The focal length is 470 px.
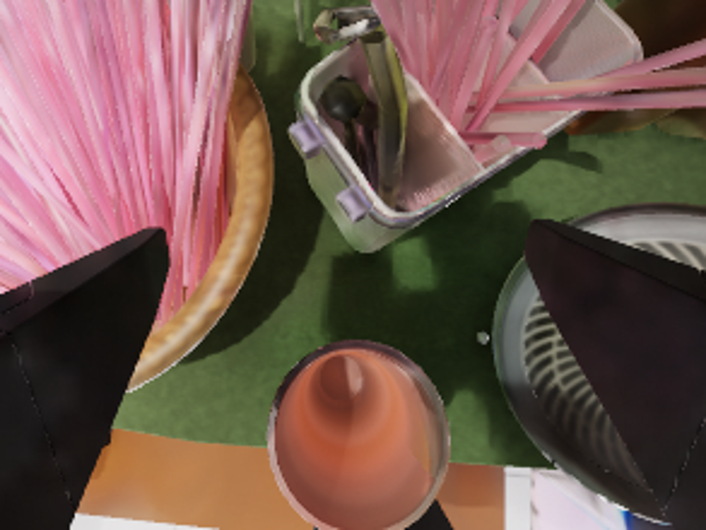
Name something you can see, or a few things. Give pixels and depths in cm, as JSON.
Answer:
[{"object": "pink straws", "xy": [468, 32], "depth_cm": 24.1}]

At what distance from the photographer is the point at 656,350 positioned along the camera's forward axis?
82 mm

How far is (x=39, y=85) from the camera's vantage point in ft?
0.801

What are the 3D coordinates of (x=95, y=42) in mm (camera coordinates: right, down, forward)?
(-150, -130, 242)

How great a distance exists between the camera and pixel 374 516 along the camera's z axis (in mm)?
246

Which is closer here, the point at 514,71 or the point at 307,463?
the point at 514,71

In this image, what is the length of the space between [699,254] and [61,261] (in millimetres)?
405

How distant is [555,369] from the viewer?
0.340 meters

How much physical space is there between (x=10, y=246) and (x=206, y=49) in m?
0.198

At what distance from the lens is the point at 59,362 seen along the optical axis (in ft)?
0.230

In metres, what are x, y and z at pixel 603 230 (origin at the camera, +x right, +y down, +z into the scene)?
(0.157, -0.026, 0.319)

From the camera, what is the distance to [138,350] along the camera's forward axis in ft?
0.313

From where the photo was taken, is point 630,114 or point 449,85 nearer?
point 449,85

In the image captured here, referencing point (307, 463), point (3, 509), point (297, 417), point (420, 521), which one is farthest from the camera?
point (420, 521)

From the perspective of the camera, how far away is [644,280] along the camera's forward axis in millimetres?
82

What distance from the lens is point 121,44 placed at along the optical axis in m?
0.243

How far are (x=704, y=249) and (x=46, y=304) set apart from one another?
1.122 ft

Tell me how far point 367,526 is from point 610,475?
0.609ft
